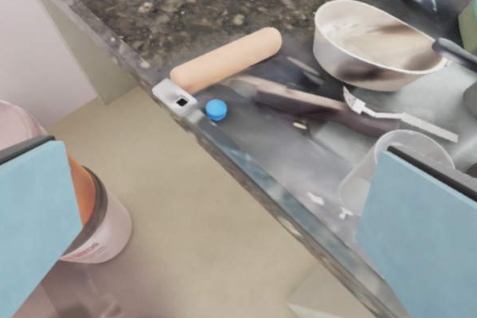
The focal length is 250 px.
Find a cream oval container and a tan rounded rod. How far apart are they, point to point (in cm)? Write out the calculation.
Cream oval container: pixel (372, 36), depth ≈ 40.5 cm
Tan rounded rod: pixel (269, 39), depth ≈ 37.8 cm
Offset across the image ≈ 17.2 cm
Depth offset = 40.5 - 37.8 = 2.7 cm
Total distance = √(offset across the image² + depth offset²) = √(17.2² + 2.7²) = 17.4 cm
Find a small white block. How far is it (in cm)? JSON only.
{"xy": [168, 87], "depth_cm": 34.9}
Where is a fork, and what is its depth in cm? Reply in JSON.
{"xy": [412, 121], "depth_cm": 33.7}
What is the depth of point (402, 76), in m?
0.338
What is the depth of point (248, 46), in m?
0.370
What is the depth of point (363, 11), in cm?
39.2
